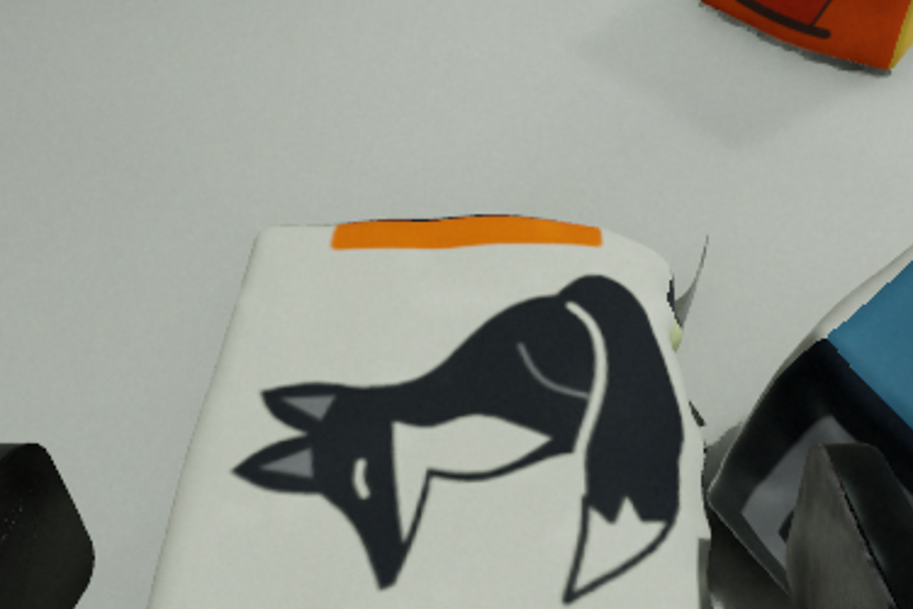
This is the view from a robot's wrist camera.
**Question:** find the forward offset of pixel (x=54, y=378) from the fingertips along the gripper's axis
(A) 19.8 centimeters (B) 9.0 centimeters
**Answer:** B

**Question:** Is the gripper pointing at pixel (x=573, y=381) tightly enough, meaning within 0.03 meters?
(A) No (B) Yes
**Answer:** B

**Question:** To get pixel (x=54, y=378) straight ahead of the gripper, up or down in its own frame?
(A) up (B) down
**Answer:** B

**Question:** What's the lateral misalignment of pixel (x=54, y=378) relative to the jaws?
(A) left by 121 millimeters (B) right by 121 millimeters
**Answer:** A

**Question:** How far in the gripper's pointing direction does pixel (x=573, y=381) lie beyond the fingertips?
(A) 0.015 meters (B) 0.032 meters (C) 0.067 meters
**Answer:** A

